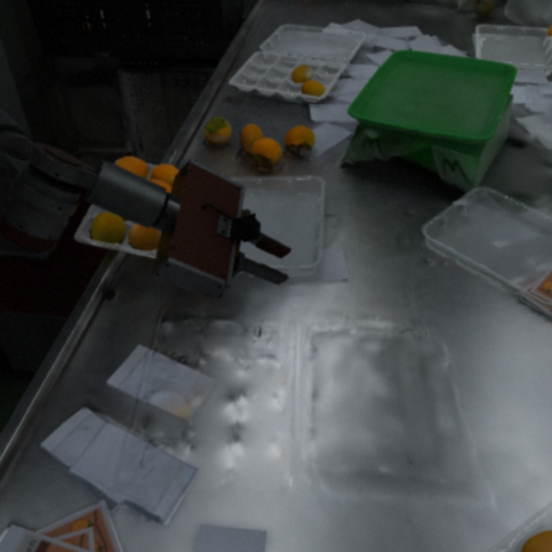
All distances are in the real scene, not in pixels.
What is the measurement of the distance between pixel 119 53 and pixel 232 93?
718mm

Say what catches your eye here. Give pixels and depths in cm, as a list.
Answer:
- open container (516, 42): 136.6 cm
- green tray (433, 104): 93.6 cm
- backing papers (124, 469): 58.2 cm
- black plastic crate (209, 26): 164.0 cm

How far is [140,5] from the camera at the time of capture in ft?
5.31

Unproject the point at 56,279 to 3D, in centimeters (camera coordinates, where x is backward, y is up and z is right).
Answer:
(-152.3, -1.1, -59.8)

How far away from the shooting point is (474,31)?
1.43 metres

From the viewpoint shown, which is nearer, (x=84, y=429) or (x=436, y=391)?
(x=84, y=429)

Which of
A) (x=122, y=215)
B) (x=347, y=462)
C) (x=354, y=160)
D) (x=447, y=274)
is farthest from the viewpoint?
(x=354, y=160)

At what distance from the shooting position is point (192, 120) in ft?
3.53

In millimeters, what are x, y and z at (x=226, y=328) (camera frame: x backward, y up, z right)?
(-725, -67, -64)

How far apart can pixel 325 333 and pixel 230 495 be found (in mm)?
238

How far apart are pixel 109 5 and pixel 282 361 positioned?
1.38m

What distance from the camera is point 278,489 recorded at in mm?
572

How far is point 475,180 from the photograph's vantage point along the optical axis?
2.936 feet

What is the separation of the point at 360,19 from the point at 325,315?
1052 mm

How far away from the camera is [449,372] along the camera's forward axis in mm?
679

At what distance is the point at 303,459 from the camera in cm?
59.6

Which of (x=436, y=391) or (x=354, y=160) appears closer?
(x=436, y=391)

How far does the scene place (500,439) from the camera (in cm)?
61.6
